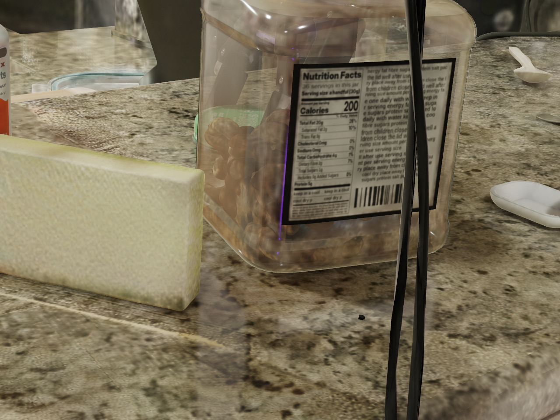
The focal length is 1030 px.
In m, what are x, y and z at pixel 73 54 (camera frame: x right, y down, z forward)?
(-0.285, -0.215, 1.428)

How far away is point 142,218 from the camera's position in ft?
1.601

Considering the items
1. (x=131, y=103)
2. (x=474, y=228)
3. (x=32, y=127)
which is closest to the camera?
(x=474, y=228)

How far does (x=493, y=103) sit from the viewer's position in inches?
35.64

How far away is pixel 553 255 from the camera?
59.8 centimetres

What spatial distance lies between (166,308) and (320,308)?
0.076 metres

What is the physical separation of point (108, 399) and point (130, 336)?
2.13 inches

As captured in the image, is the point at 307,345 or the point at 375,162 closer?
the point at 307,345

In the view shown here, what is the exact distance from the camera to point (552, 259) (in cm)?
59.3

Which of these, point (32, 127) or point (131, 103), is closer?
point (32, 127)

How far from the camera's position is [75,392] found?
16.84 inches

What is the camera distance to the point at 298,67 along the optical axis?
49.8 cm

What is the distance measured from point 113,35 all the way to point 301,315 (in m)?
1.128

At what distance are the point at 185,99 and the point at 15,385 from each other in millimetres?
451

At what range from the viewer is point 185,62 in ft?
3.453

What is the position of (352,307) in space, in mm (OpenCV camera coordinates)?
(36, 49, 518)

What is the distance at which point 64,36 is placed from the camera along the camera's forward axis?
1523 mm
